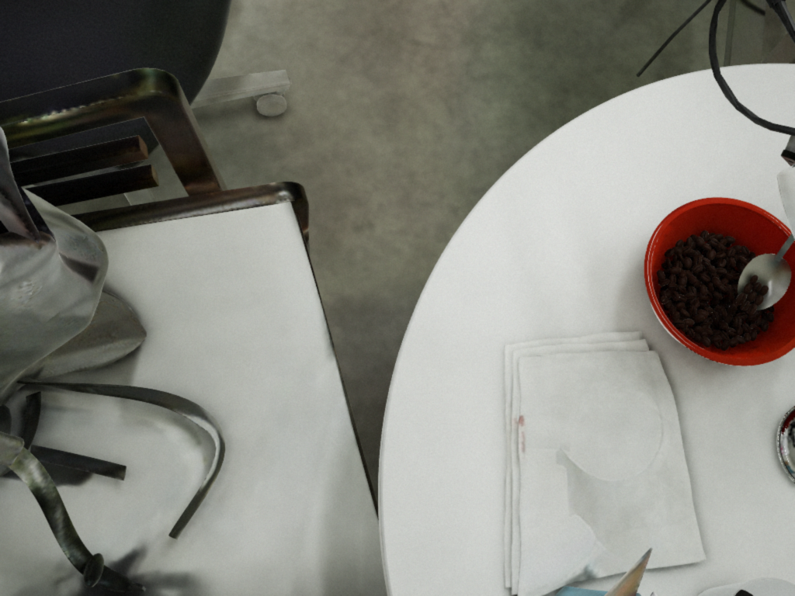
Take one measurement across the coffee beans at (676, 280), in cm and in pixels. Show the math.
Actual size: about 3.2 cm
Endpoints: (675, 266), (678, 300)
Size in pixels = sqrt((678 - 675)^2 + (300 - 266)^2) = 34 px
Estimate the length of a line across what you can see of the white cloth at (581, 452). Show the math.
Actual size: about 21.4 cm
Endpoints: (559, 338), (606, 576)
Size in pixels = sqrt((606 - 559)^2 + (576 - 338)^2) = 243 px
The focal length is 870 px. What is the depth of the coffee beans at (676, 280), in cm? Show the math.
Depth = focal length * actual size / size in pixels = 870 * 3.2 / 34 = 81.9 cm
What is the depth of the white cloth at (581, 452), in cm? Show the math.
Depth = focal length * actual size / size in pixels = 870 * 21.4 / 243 = 76.6 cm
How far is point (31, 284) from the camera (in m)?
0.694
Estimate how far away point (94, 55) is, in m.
1.158
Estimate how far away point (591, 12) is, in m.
1.828
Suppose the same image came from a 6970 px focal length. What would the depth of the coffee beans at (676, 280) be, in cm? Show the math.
Depth = focal length * actual size / size in pixels = 6970 * 3.2 / 34 = 656.0 cm
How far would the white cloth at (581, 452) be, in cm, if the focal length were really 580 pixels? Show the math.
Depth = focal length * actual size / size in pixels = 580 * 21.4 / 243 = 51.1 cm
